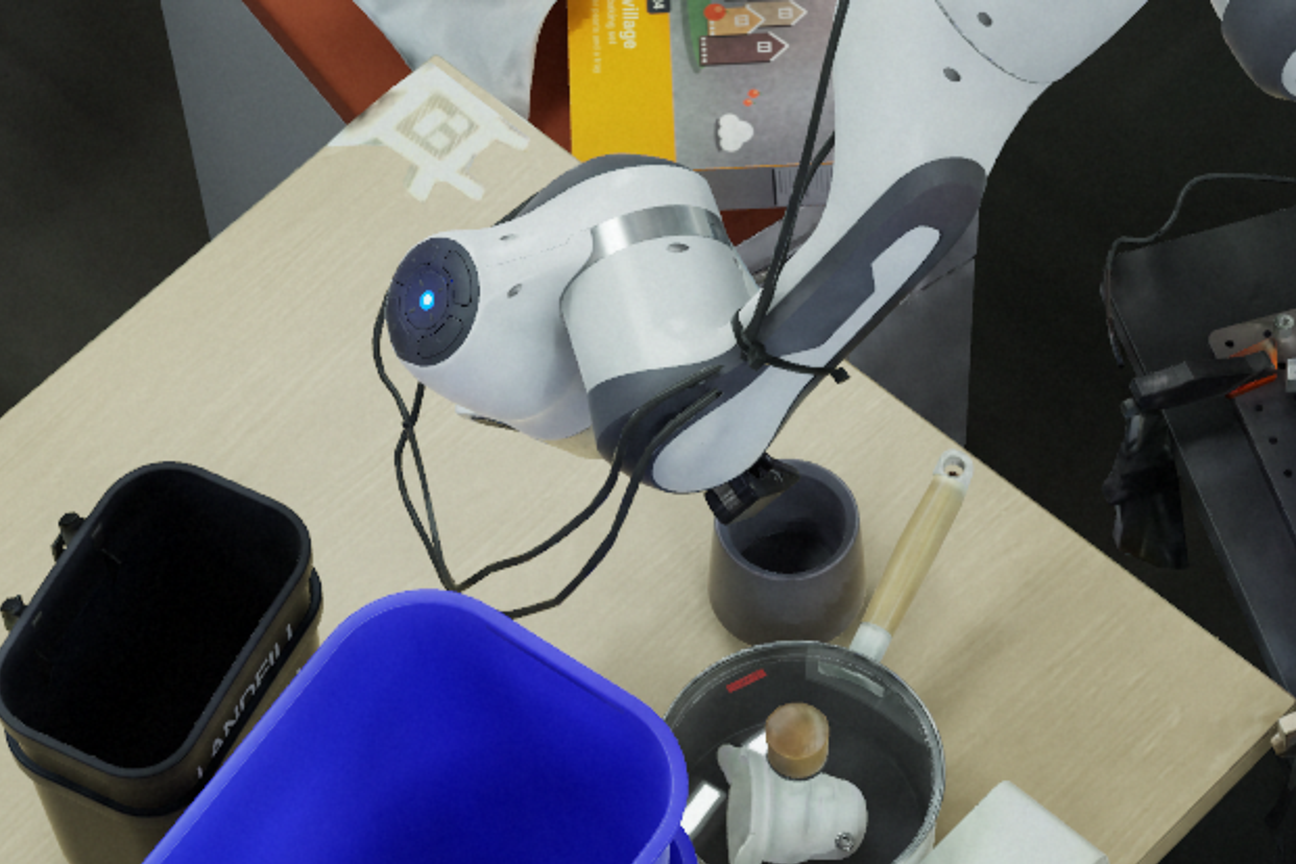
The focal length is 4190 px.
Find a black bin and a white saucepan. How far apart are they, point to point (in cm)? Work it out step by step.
Black bin: pixel (140, 741), depth ≈ 247.4 cm
White saucepan: pixel (892, 583), depth ≈ 246.6 cm
Offset across the image ≈ 45.3 cm
Depth offset = 247.4 - 246.6 = 0.8 cm
Straight-line distance = √(offset across the image² + depth offset²) = √(45.3² + 0.8²) = 45.3 cm
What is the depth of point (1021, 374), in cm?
352.7
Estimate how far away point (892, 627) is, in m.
2.46
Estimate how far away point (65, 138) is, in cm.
372.0
